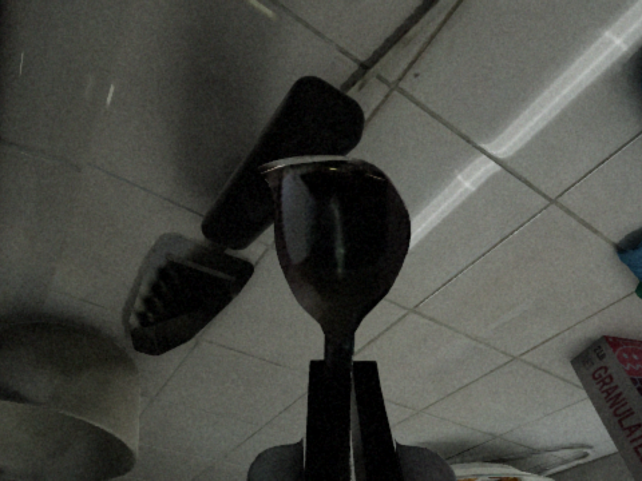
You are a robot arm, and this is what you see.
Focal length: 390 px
**Question:** Estimate the camera's range to the wooden chopstick near [355, 90]. Round it.
**Answer:** The image puts the wooden chopstick near [355, 90] at a depth of 0.16 m.

**Question:** what is distance between the wooden chopstick near [355, 90] and the black handled utensil near [327, 122]
Round it.
**Answer:** Going straight from the wooden chopstick near [355, 90] to the black handled utensil near [327, 122] covers 0.05 m.

**Question:** please estimate depth for the black handled utensil near [327, 122]
Round it.
**Answer:** The z-distance from the camera to the black handled utensil near [327, 122] is 0.12 m.

**Question:** Distance of the spoon near [321, 211] from the lens? Round it.
**Answer:** The spoon near [321, 211] has a depth from the camera of 0.10 m.

**Question:** Is point [216, 159] less than 0.34 m out from the lens? True or false?
**Answer:** true

**Question:** Which of point [309, 177] and point [179, 313] is at the greater distance from the camera?
**Answer:** Seen from the camera, of point [309, 177] and point [179, 313] the further one is point [179, 313].

**Question:** camera to point [18, 440] distance pls
Round it.
**Answer:** The camera is separated from point [18, 440] by 0.30 m.

**Question:** For this image, determine the depth of point [515, 150]. Round it.
**Answer:** The distance from the camera to point [515, 150] is 0.19 m.

